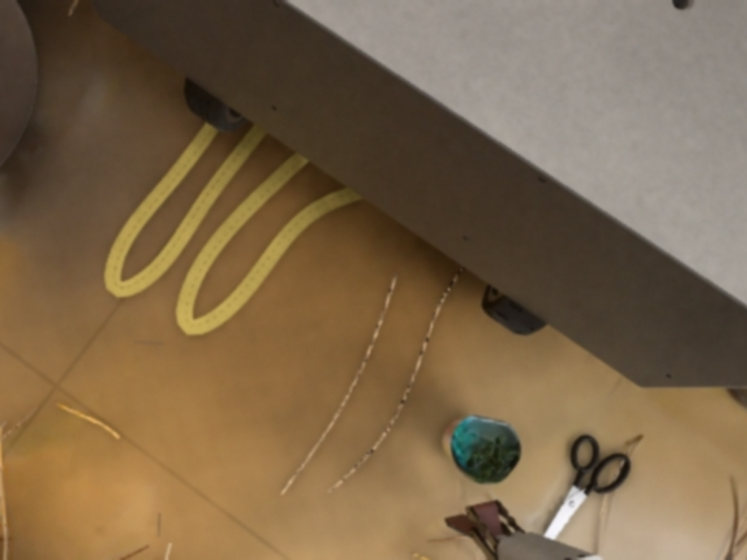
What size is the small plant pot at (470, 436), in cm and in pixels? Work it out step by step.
Actual size ≈ 7.1 cm
Edge pixels: (457, 420), (510, 472)
Apparent size = √((510 − 457)² + (472 − 420)²) = 74 px
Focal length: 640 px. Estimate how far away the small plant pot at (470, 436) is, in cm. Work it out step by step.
Distance from the camera = focal length × actual size / apparent size = 640 × 7.1 / 74 = 61.4 cm
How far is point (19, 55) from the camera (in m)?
0.699
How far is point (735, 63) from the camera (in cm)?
34.3
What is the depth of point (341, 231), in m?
0.732
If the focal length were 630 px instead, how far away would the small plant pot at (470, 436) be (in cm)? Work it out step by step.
Distance from the camera = focal length × actual size / apparent size = 630 × 7.1 / 74 = 60.4 cm
